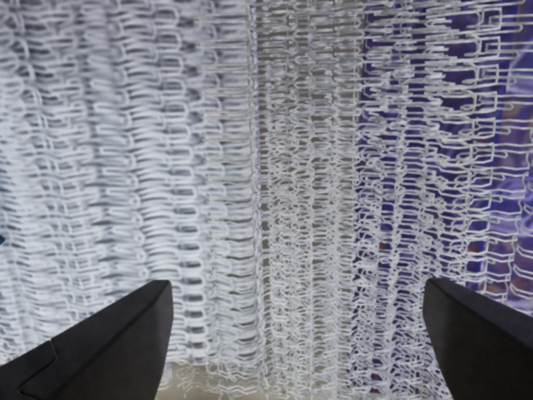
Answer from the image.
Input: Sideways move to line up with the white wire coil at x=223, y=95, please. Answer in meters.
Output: 0.024 left
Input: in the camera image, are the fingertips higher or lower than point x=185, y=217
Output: lower
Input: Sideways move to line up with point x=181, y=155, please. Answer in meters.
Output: 0.042 left
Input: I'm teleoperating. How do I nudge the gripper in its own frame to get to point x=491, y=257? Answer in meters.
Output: 0.078 right / 0.018 down / 0.063 forward
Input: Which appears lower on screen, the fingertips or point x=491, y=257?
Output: the fingertips
